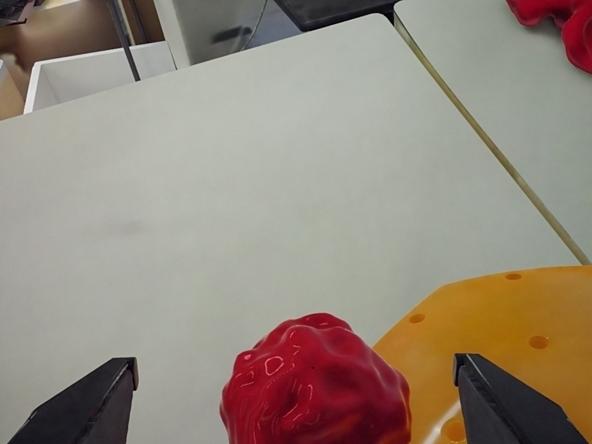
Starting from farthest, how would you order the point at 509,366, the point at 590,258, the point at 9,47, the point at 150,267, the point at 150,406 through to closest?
the point at 9,47, the point at 150,267, the point at 590,258, the point at 150,406, the point at 509,366

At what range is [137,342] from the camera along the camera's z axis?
429mm

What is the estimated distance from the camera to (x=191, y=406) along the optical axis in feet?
1.298

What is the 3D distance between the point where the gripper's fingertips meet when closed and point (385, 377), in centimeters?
1.4

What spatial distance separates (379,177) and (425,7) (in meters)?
0.228

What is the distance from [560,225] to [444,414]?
340 mm

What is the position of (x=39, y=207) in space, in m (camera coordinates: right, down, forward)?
(-0.195, -0.011, 0.519)

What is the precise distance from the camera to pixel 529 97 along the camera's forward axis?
1.781 feet

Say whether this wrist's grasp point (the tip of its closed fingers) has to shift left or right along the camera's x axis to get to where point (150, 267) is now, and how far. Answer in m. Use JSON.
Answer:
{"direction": "left", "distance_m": 0.100}

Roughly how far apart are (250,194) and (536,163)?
210 mm

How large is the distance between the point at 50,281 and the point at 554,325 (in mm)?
385

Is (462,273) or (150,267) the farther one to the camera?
(150,267)

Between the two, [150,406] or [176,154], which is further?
[176,154]

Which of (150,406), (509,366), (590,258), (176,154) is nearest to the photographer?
(509,366)

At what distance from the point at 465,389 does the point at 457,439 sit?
0.062 meters

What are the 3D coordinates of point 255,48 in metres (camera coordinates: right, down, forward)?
(-0.037, -0.158, 0.623)

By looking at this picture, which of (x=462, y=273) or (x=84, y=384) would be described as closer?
(x=84, y=384)

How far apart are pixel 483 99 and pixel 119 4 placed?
4.682ft

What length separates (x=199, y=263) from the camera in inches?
18.35

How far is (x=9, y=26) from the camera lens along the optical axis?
173.3cm

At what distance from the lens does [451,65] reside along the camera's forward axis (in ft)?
1.908

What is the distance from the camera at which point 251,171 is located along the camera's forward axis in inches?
20.51

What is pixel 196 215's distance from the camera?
1.628 feet

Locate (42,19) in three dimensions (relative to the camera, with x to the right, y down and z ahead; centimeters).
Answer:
(-65.1, -52.0, 174.8)

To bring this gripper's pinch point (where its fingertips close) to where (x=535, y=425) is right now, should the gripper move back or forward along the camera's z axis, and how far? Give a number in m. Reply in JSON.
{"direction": "back", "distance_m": 0.024}

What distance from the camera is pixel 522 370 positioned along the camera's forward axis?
0.496 ft

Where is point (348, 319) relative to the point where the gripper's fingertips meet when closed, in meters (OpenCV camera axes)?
(0.033, 0.038, 0.320)
